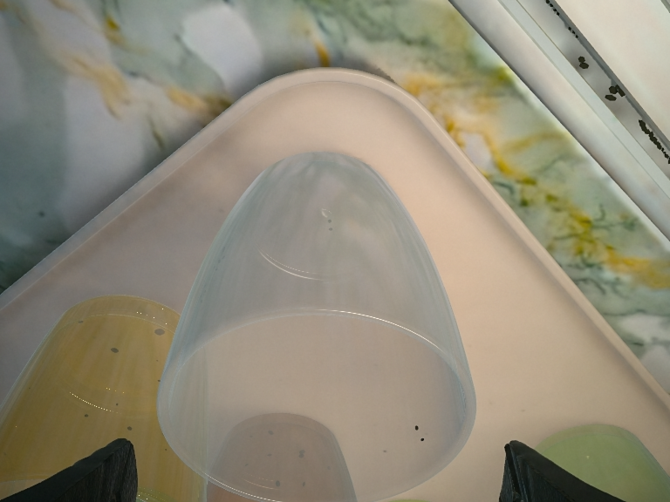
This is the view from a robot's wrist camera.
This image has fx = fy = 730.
- the clear glass seen at (329, 407) distance from fingertips: 4 centimetres.
- lateral correction for the spot at (44, 100): Left: 8 centimetres.
- side offset from the jaws to the spot at (124, 1): Left: 5 centimetres.
